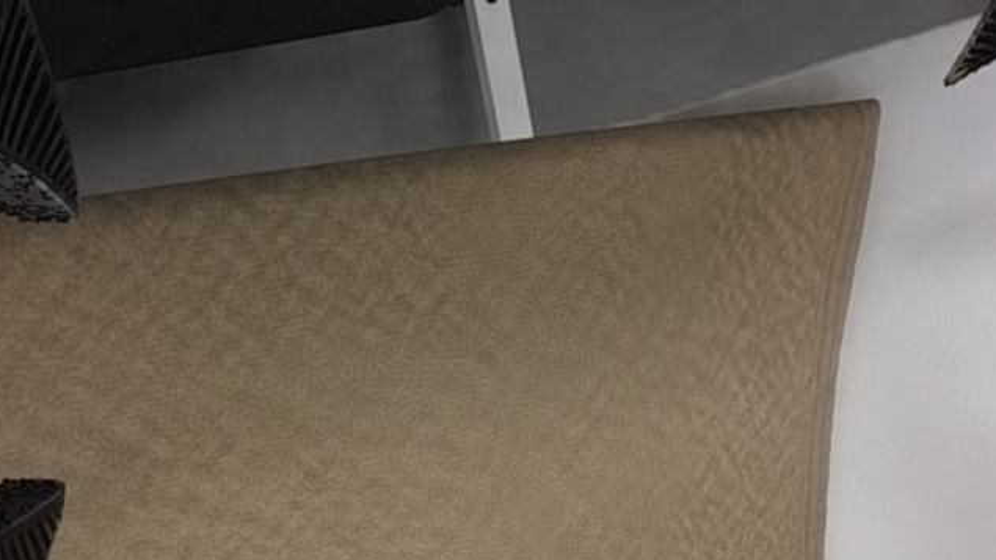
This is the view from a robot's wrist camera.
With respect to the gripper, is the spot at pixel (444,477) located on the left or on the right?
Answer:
right
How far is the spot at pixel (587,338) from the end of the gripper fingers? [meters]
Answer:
0.195 m
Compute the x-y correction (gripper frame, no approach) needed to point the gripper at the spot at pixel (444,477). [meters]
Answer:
0.063 m to the right and 0.038 m down
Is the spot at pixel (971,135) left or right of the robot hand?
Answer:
right
